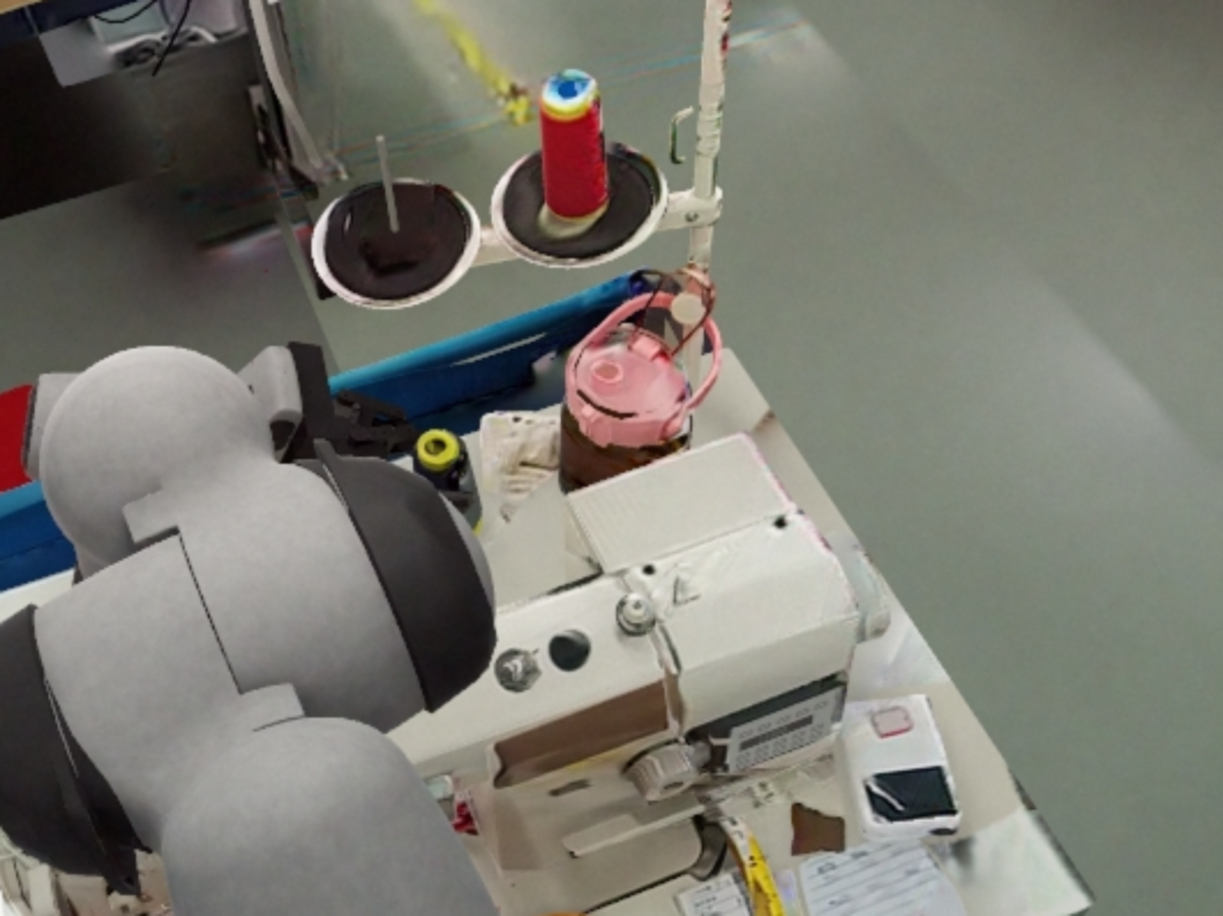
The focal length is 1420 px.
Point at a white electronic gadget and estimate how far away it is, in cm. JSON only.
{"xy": [905, 797], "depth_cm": 98.0}
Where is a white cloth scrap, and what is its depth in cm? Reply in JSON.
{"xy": [513, 453], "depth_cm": 121.0}
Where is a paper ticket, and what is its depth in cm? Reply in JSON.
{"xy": [917, 912], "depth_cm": 96.2}
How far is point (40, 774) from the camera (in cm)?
50.9
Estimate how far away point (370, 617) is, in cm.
53.2
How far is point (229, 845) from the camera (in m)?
0.456
